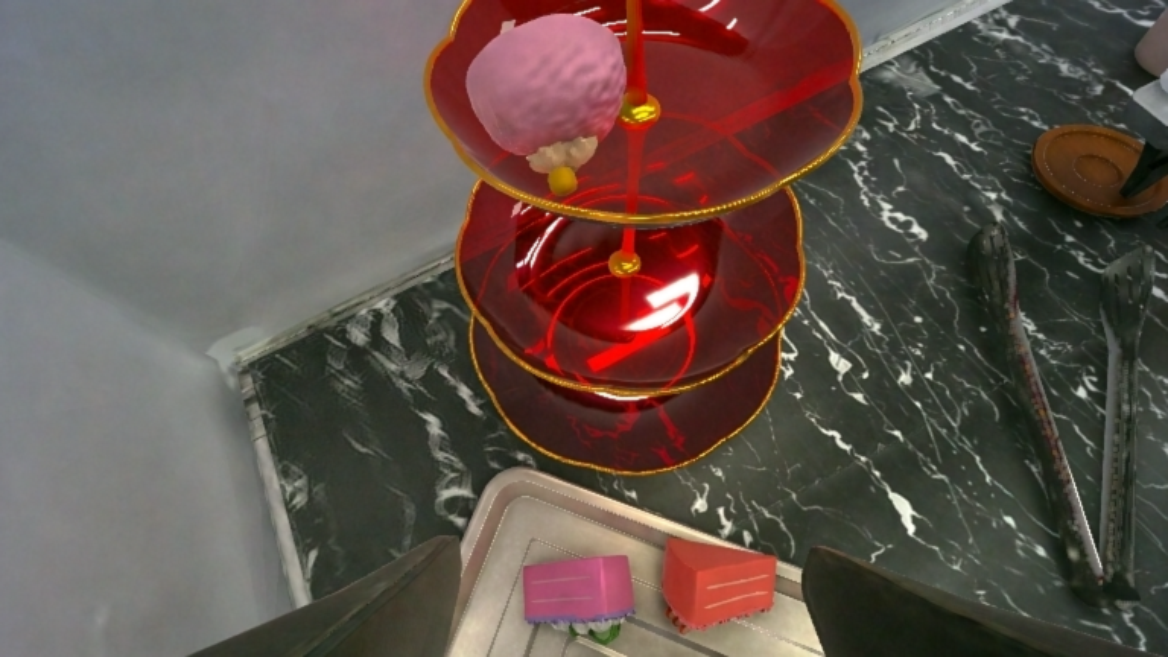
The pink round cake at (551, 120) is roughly 4.9 cm across.
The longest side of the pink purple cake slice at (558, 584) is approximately 7.2 cm.
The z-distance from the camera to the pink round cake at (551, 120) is 15.7 cm.
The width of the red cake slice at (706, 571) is 4.5 cm.
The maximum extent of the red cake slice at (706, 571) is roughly 7.1 cm.
